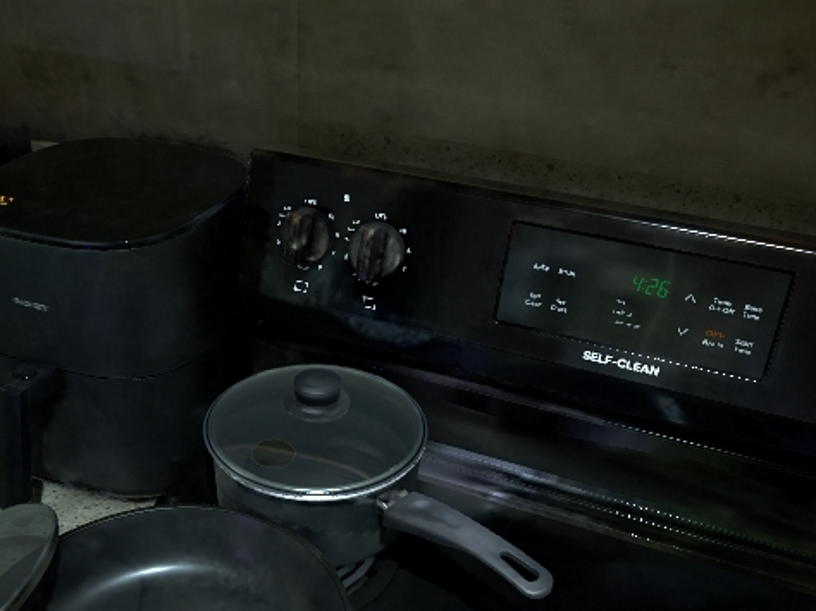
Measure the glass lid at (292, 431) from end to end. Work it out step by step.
Physical size ≈ 19.4 cm
Edges: (203, 431), (428, 431)
Size in pixels = 428 − 203 = 225 px
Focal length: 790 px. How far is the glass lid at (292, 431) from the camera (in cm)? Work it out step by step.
Depth = focal length × physical size ÷ size in pixels = 790 × 19.4 ÷ 225 = 68.1 cm
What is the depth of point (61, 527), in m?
0.788
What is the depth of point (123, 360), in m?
0.730
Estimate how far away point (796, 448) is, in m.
0.670
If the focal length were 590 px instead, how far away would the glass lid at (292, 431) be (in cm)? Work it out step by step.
Depth = focal length × physical size ÷ size in pixels = 590 × 19.4 ÷ 225 = 50.9 cm
